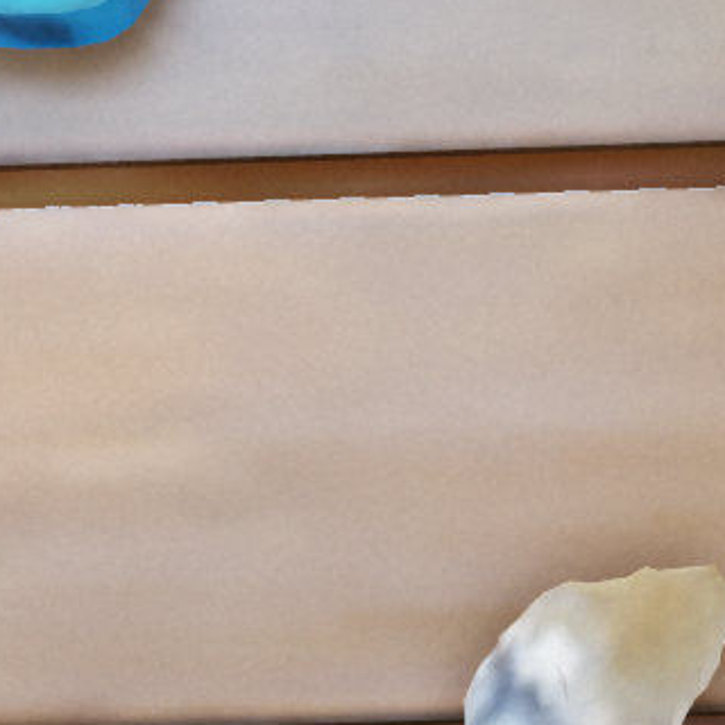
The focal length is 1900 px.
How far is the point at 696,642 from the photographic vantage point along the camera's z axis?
0.17 m

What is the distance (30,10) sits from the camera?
20.1 centimetres

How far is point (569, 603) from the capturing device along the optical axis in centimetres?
17.2

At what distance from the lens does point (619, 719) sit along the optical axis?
0.17 metres

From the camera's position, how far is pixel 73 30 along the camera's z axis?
0.20 m
